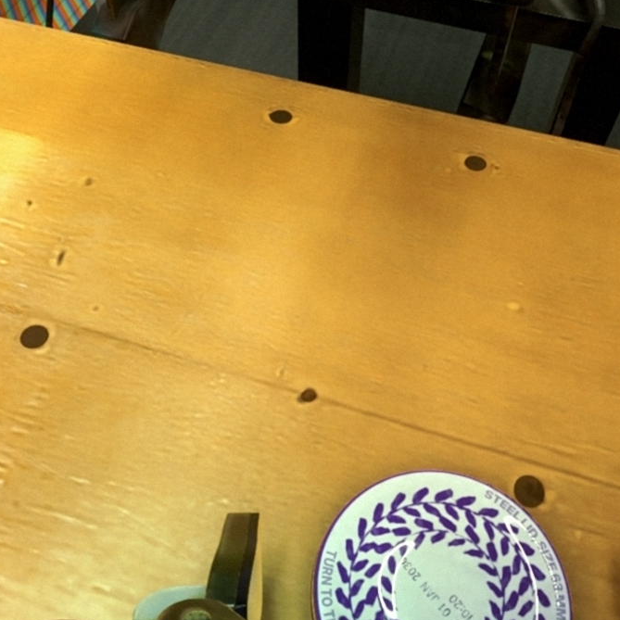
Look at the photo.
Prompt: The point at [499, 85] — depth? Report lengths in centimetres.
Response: 38.9 centimetres

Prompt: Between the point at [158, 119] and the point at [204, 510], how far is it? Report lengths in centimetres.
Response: 16.5 centimetres

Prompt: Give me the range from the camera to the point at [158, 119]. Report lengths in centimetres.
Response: 29.1 centimetres

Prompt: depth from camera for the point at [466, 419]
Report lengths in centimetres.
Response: 21.5 centimetres

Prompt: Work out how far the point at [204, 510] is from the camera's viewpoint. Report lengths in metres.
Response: 0.198 metres

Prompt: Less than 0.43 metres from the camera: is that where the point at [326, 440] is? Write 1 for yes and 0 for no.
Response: 1

